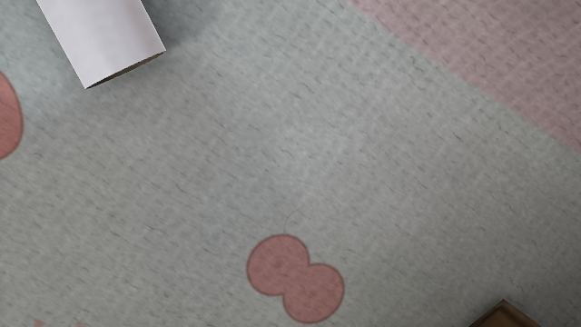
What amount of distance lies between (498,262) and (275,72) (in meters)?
0.180

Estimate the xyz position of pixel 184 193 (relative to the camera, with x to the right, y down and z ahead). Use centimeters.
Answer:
(-5.8, 1.6, 31.4)

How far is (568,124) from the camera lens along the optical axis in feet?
1.101

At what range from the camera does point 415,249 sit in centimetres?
33.8

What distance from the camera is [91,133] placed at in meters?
0.303

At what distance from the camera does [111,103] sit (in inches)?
11.86

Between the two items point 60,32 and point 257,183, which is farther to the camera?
point 257,183

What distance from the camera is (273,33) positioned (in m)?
0.311

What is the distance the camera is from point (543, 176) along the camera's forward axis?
1.152 feet

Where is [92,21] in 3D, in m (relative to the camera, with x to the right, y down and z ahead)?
(-0.087, -0.062, 0.251)

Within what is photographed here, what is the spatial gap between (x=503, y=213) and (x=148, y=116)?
0.218 m

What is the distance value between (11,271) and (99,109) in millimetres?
103

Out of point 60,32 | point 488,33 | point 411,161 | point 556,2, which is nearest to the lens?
point 60,32

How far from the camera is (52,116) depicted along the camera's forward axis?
0.299m

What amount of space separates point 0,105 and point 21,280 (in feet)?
0.317

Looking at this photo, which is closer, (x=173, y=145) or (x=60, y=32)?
(x=60, y=32)

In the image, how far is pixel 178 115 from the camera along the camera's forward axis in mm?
306

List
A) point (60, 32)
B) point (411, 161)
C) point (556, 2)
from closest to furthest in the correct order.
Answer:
point (60, 32) → point (556, 2) → point (411, 161)

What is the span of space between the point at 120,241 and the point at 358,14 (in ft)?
0.596

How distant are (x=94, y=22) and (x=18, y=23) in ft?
0.211

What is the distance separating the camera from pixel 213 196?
317 millimetres

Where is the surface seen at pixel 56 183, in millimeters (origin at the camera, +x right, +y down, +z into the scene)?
(-125, 11, 306)

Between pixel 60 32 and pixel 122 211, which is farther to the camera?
pixel 122 211
